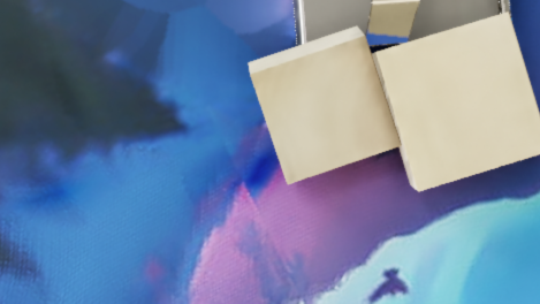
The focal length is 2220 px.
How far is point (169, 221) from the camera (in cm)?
97.6
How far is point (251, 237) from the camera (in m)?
0.974
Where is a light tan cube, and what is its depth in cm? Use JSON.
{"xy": [331, 90], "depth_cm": 93.2}
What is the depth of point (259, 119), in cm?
98.6
